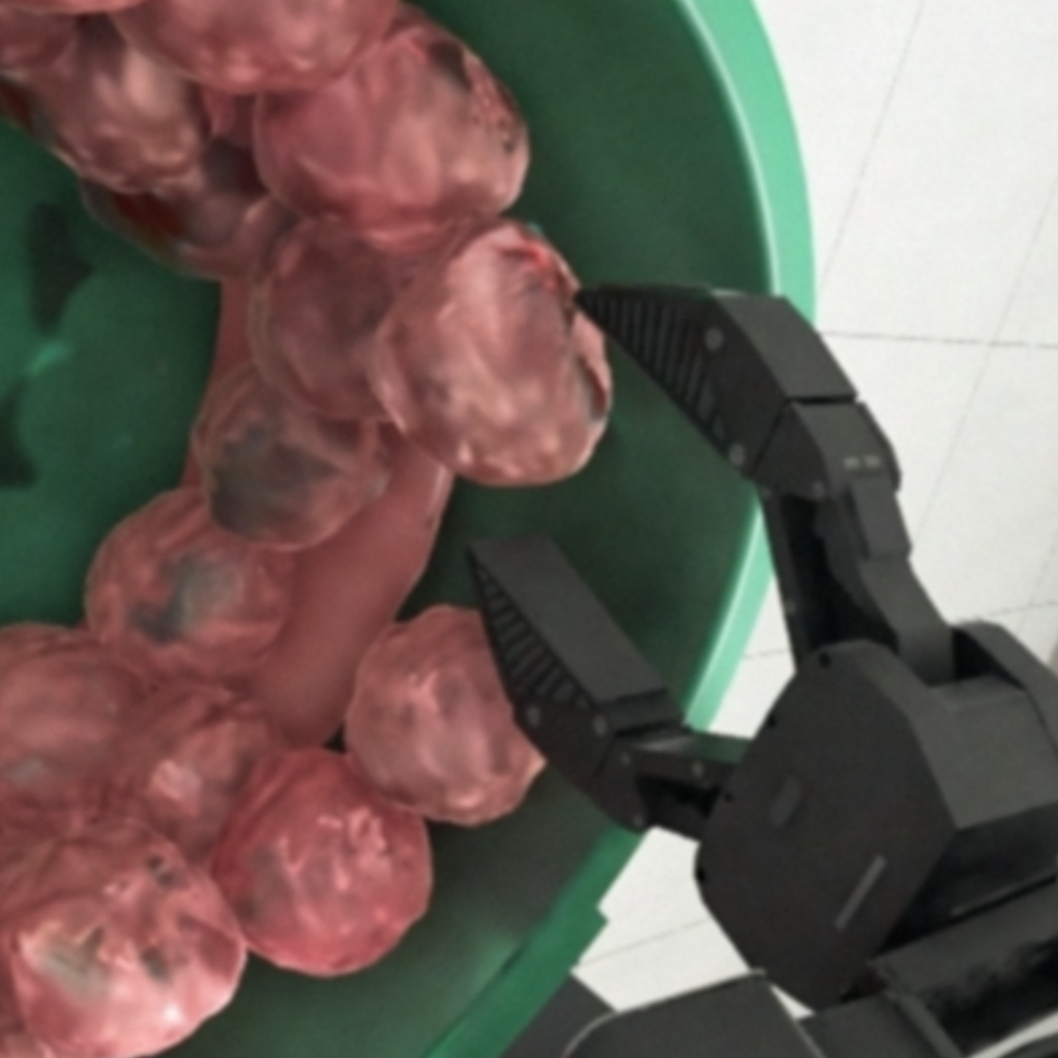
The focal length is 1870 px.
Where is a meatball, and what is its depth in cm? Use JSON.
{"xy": [489, 338], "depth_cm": 48.1}
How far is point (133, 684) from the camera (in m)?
0.572
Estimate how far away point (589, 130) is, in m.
0.490
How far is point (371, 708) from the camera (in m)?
0.531
